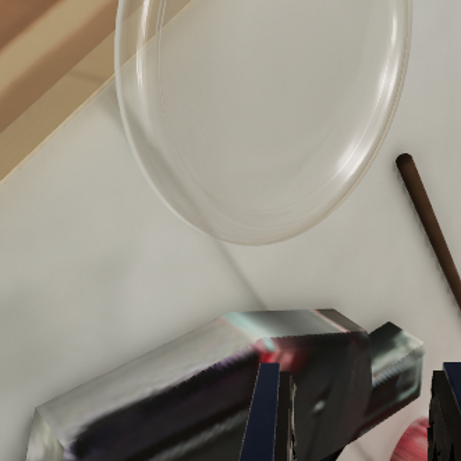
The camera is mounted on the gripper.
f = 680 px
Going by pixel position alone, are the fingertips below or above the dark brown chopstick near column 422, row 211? Below.
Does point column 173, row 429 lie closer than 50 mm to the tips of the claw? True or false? False.
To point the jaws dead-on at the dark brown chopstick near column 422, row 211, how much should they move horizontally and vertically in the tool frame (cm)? right: 4.2, down: 1.6
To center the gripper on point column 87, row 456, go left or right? left
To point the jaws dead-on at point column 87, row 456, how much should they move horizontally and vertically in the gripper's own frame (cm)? left: 6.4, down: 3.2
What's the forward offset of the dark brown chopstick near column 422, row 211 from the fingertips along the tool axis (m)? 0.183
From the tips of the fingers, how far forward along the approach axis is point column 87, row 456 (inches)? 1.3
